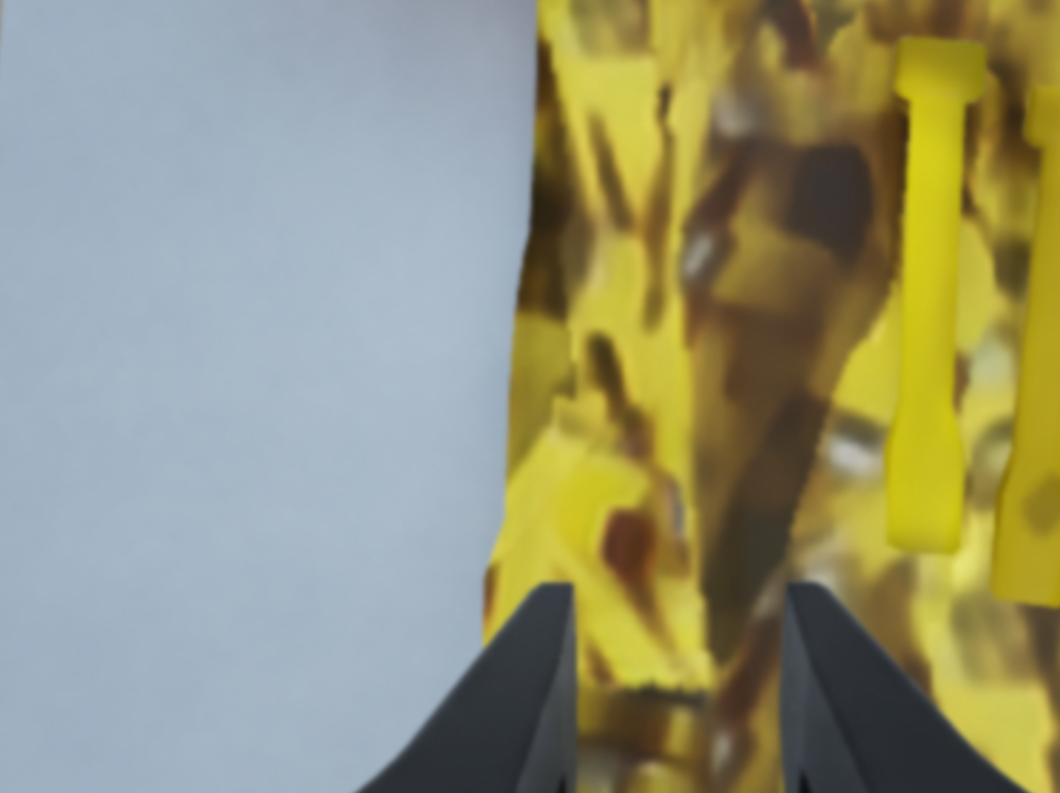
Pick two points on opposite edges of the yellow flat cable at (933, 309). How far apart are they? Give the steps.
Real span ≈ 6.0 cm
Endpoints: (928, 553), (939, 40)
Span in the image = √((939 − 928)² + (553 − 40)²) = 513 px
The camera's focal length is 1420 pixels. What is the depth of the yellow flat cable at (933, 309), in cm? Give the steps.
Distance from the camera = focal length × real span ÷ span in the image = 1420 × 6.0 ÷ 513 = 16.6 cm
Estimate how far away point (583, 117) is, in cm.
17.9
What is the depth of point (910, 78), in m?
0.17
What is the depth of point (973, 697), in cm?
15.8
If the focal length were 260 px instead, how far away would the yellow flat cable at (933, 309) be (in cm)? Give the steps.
Distance from the camera = focal length × real span ÷ span in the image = 260 × 6.0 ÷ 513 = 3.0 cm
